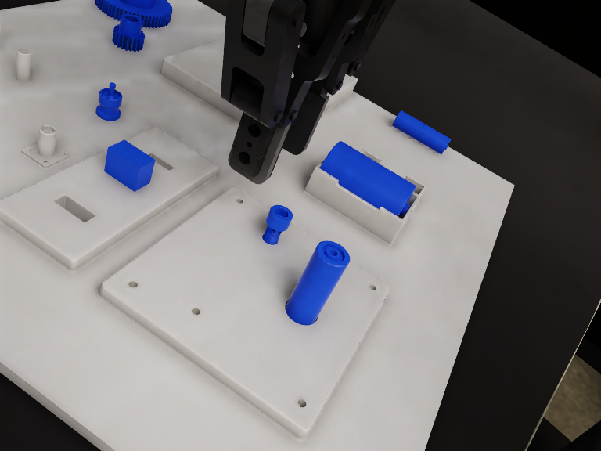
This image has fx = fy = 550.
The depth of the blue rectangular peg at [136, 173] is 28 centimeters.
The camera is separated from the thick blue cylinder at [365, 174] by 34 centimeters.
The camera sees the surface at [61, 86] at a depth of 35 centimeters.
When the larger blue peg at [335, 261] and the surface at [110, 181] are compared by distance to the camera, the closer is the larger blue peg at [335, 261].
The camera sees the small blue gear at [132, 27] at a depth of 40 centimeters.
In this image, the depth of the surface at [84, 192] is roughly 28 centimeters.
